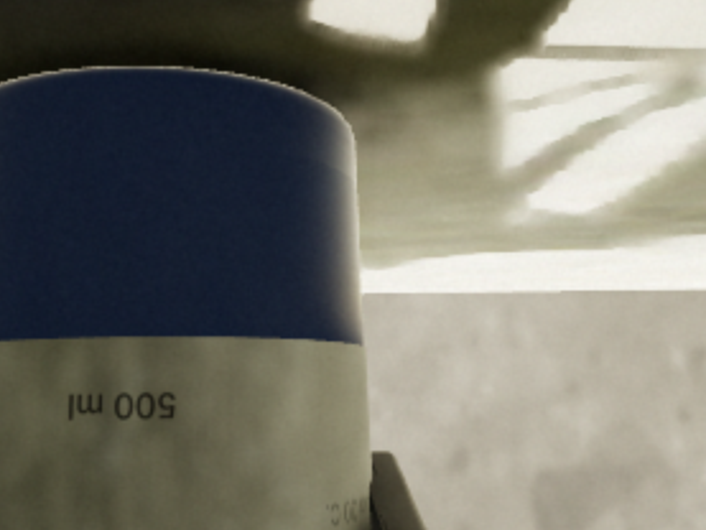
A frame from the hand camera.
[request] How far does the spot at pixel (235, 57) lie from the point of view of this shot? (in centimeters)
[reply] 12.8
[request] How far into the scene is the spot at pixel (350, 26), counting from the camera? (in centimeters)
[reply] 11.9
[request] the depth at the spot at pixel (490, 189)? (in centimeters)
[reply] 22.0
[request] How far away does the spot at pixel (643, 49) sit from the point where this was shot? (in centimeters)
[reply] 13.3
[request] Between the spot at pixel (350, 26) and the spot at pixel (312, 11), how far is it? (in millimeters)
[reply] 7
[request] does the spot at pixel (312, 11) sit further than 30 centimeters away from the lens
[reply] no
